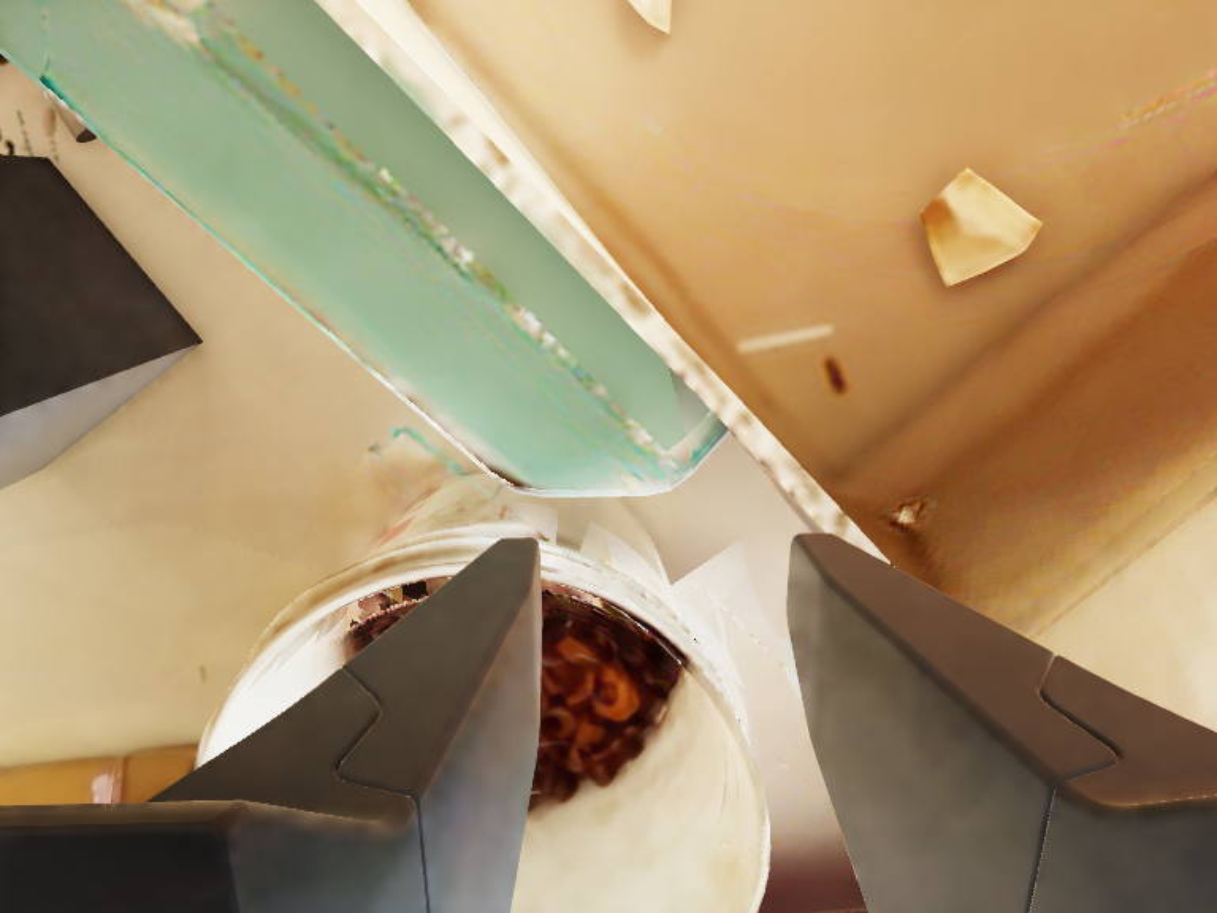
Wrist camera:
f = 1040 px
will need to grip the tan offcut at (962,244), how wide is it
0.017 m
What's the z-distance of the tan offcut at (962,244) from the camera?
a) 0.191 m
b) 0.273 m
a
